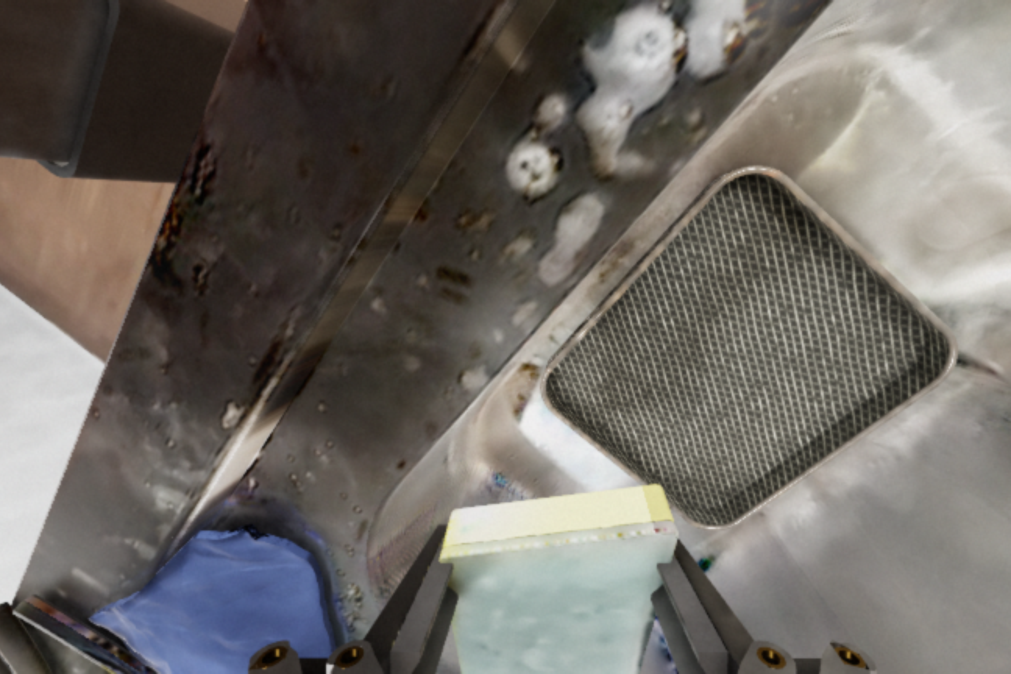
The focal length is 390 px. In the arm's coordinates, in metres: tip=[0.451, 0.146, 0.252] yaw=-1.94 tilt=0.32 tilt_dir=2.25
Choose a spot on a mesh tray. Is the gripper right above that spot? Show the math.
Mesh tray: at (690, 381)
Going straight down, the gripper lands at: (582, 367)
Gap right in the image ≈ 0.094 m
Gap up in the image ≈ -0.008 m
Image right, in the arm's axes = (cos(yaw), sin(yaw)) = (cos(-1.94), sin(-1.94)) = (-0.361, -0.933)
Image up, in the arm's axes = (-sin(yaw), cos(yaw)) = (0.933, -0.361)
Move = gap right × image right + gap up × image up = 0.094 × (-0.361, -0.933) + (-0.008) × (0.933, -0.361) = (-0.041, -0.085) m
New position = tip + move = (0.451, 0.146) + (-0.041, -0.085) = (0.410, 0.061) m
Distance to move = √((-0.041)² + (-0.085)²) = 0.094 m
Lined up (within 0.02 m)? 0.094 ≥ 0.02, so no
